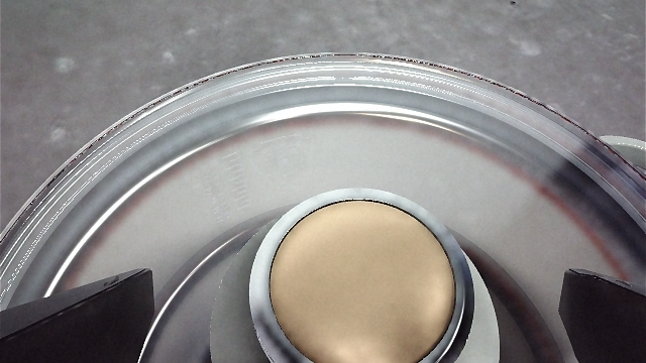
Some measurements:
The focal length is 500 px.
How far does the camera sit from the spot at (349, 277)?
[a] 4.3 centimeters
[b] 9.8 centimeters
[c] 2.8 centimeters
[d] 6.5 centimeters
b
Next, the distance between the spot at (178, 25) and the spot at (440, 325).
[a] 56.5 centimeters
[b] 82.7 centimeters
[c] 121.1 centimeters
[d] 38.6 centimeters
d
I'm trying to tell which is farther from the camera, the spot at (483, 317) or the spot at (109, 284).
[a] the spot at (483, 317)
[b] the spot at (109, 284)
a
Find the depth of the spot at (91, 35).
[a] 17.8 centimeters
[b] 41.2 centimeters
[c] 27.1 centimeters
b
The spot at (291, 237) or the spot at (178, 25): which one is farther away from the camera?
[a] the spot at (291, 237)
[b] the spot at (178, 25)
b
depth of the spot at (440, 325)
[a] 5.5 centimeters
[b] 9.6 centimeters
b
